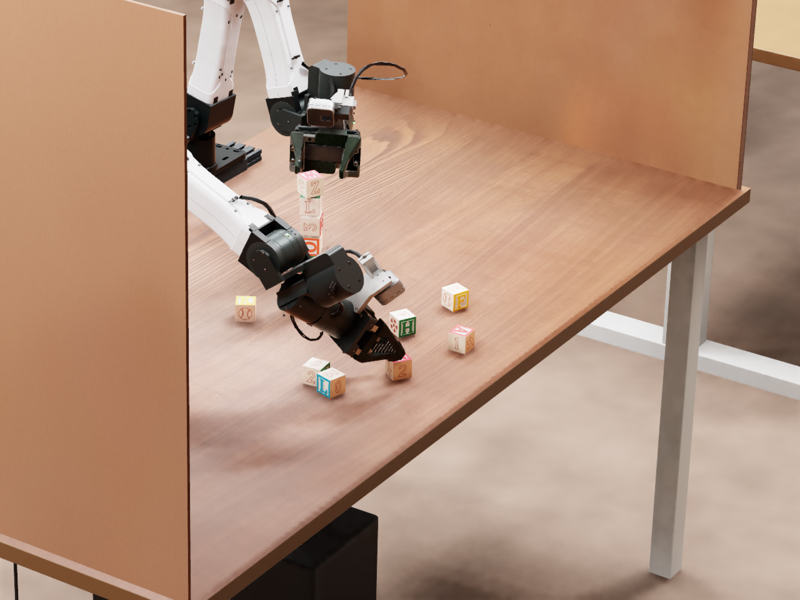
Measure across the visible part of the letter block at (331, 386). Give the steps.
Actual span: about 4.7 cm
Endpoints: (331, 367), (331, 398)
Span in the image = 398 - 367 = 31 px
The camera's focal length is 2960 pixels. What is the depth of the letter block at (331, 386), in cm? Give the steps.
Distance = focal length * actual span / span in the image = 2960 * 4.7 / 31 = 448.8 cm
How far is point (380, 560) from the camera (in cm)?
526.4
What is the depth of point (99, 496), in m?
3.770
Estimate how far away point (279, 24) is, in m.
4.643
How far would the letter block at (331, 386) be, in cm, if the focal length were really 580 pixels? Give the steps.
Distance = focal length * actual span / span in the image = 580 * 4.7 / 31 = 87.9 cm
